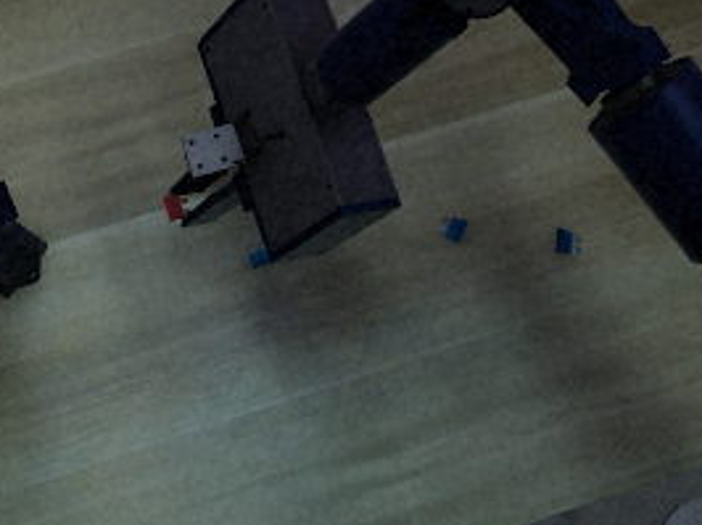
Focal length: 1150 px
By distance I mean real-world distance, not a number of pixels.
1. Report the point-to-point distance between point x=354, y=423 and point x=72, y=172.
I get 11.3 in.
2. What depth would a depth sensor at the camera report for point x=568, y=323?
It's roughly 35.5 in from the lens.
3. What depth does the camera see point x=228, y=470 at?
It's 32.6 in away.
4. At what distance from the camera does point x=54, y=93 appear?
Somewhere near 35.2 in.
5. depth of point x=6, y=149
Roughly 34.5 in.
